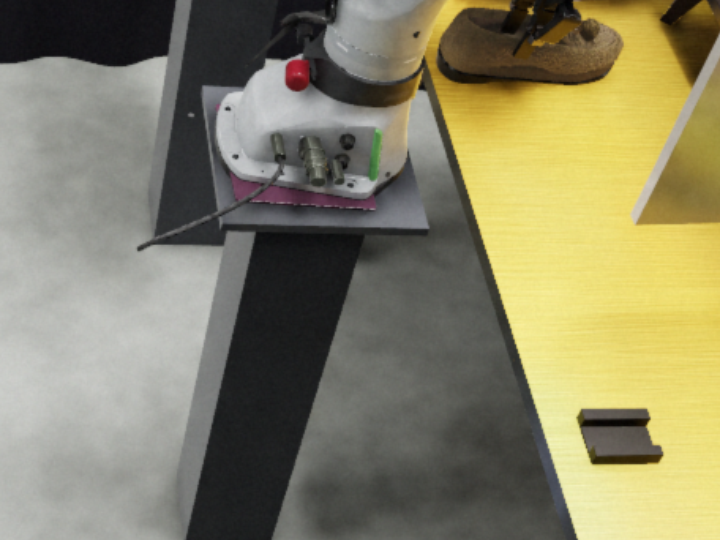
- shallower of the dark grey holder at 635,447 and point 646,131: dark grey holder at 635,447
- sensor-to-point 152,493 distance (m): 2.23
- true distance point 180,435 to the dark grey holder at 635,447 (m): 1.00
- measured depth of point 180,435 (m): 2.32
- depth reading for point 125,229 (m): 2.59
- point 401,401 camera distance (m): 2.46
